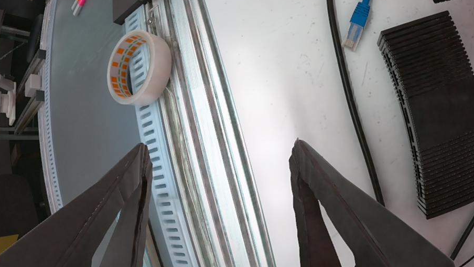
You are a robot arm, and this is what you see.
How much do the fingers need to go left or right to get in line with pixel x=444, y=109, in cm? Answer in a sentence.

I need to move sideways to line up with pixel x=444, y=109, and the move is 15.4 cm right.

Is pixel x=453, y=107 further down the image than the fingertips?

No.

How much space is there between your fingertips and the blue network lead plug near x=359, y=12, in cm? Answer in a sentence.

Measured from the fingertips, the blue network lead plug near x=359, y=12 is 16.0 cm away.

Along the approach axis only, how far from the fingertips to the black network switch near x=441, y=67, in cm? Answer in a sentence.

The gripper's remaining advance to be level with the black network switch near x=441, y=67 is 3.8 cm.

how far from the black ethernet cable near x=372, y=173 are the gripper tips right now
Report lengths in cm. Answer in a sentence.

Measured at the fingertips, my distance to the black ethernet cable near x=372, y=173 is 13.0 cm.

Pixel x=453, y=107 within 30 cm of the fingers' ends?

yes

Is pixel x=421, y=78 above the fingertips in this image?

Yes.

